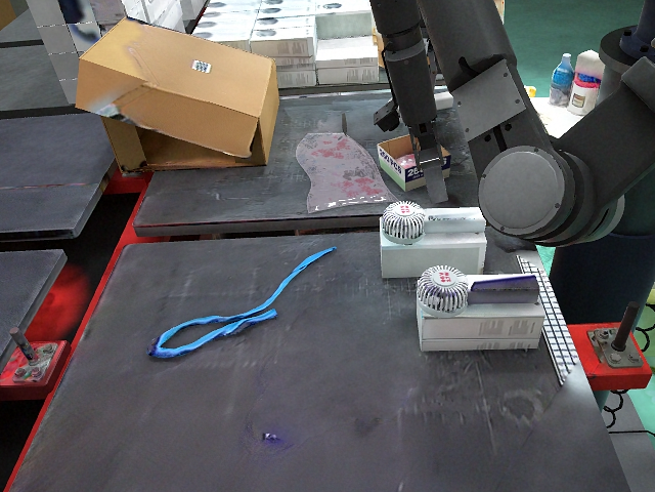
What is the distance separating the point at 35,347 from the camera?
776 millimetres

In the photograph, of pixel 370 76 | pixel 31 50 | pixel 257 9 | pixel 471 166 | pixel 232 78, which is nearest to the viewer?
pixel 471 166

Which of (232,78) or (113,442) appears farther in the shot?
(232,78)

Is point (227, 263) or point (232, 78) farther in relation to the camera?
point (232, 78)

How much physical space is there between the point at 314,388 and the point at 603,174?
1.301 ft

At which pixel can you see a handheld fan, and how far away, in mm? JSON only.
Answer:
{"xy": [525, 285], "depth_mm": 649}

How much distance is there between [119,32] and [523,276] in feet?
2.89

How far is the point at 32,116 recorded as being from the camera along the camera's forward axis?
136.5cm

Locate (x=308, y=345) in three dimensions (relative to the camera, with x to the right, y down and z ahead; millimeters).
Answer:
(-24, 129, 721)

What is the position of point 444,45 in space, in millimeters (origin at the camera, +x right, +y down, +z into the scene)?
(98, -167, 464)

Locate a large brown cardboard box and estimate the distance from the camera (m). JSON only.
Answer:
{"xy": [222, 109], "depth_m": 0.983}

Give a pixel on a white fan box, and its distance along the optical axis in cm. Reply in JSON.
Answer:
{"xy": [478, 332], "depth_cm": 67.1}

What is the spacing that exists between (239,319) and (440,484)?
0.34 meters

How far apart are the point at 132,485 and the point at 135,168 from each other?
2.161 feet

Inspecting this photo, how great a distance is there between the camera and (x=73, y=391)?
27.46 inches

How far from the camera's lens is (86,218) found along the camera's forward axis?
1.01 m

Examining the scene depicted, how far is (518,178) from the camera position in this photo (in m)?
0.43

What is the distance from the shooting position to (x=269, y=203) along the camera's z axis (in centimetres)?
96.7

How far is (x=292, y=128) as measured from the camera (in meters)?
1.16

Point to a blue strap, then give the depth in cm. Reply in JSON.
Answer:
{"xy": [244, 324], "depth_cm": 74.6}

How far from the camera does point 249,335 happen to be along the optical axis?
29.23 inches
